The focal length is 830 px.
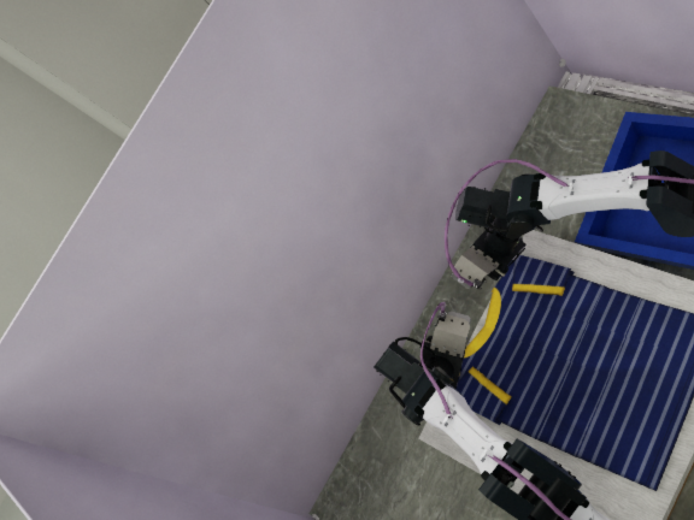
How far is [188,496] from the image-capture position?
147.7 cm

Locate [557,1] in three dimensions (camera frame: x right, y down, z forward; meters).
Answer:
(0.432, -0.531, 1.700)

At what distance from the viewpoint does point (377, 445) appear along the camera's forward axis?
70.32 inches

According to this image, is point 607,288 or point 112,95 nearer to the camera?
point 607,288

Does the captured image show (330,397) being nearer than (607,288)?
No

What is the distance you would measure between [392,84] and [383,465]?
2.578 feet

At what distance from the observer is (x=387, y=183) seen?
5.439 feet

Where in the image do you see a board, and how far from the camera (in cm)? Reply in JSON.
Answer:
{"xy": [631, 501], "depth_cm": 134.8}

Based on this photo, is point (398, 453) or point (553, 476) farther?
point (398, 453)

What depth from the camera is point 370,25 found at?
1.500m

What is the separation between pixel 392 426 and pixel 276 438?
10.30 inches

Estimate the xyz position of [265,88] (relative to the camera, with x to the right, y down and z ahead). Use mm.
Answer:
(-135, -285, 1391)

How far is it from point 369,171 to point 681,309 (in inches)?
24.58

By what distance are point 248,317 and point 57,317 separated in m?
0.361

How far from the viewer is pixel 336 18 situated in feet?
4.738

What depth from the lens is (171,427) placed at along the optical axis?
1.485 metres

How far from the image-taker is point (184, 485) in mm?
1541

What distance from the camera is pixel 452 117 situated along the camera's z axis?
5.664 feet
